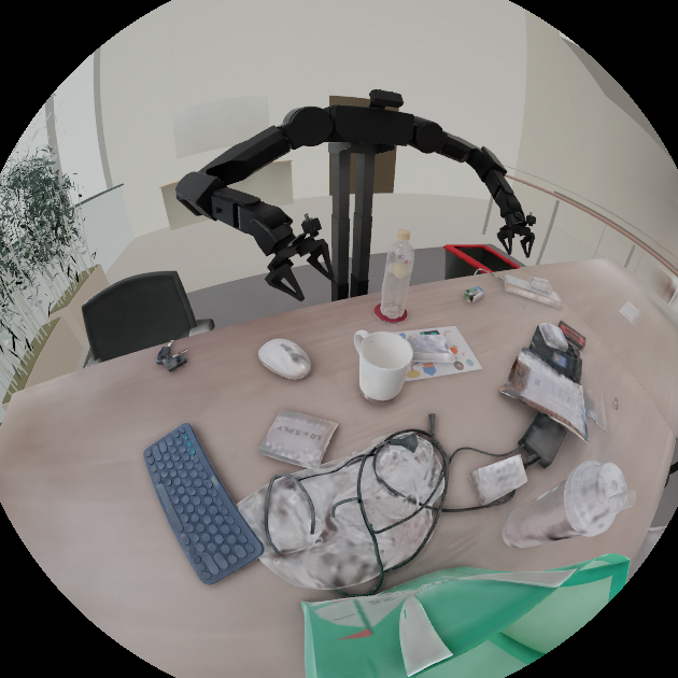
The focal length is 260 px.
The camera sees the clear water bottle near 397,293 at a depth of 59.0 cm.
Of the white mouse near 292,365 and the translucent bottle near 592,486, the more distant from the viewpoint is the white mouse.
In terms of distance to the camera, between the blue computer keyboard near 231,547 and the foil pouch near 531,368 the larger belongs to the foil pouch.
